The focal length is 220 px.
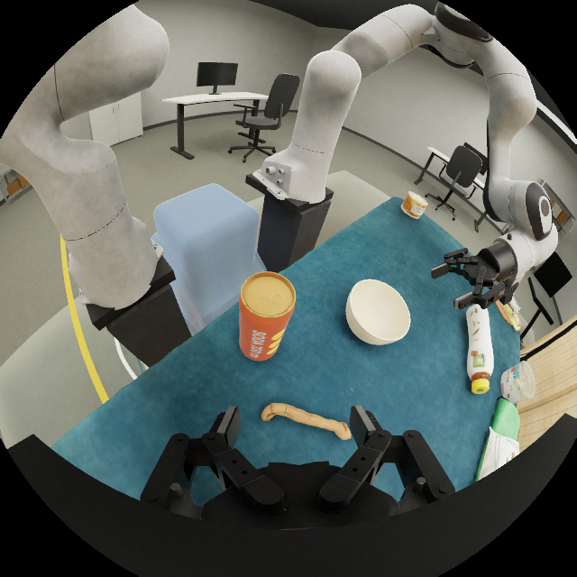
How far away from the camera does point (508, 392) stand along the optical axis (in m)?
0.316

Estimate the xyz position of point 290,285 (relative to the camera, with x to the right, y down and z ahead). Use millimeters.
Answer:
(2, -3, 233)

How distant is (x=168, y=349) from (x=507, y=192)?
81.9 centimetres

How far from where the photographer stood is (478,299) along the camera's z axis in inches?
10.83

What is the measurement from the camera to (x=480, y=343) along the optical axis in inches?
13.85

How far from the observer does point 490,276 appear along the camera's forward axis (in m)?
0.279

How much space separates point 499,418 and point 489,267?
34.1cm

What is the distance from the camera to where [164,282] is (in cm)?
34.7

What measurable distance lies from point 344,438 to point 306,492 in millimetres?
227

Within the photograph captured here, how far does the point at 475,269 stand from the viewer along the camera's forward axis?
310mm

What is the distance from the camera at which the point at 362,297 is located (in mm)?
391

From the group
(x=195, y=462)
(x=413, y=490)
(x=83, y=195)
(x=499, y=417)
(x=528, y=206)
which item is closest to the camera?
(x=413, y=490)

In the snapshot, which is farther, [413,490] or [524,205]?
[524,205]

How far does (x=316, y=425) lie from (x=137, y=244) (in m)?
0.362

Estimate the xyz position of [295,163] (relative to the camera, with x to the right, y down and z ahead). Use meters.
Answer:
(0.016, -0.302, 0.483)

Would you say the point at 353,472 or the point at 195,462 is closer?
the point at 353,472

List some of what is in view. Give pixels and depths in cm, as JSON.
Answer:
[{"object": "red can", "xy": [272, 294], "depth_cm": 22.4}, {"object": "white bottle", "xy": [484, 368], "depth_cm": 31.1}, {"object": "round food container", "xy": [414, 210], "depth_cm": 67.5}, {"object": "clear tub", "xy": [508, 389], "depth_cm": 31.5}]

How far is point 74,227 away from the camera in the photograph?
16.9 centimetres
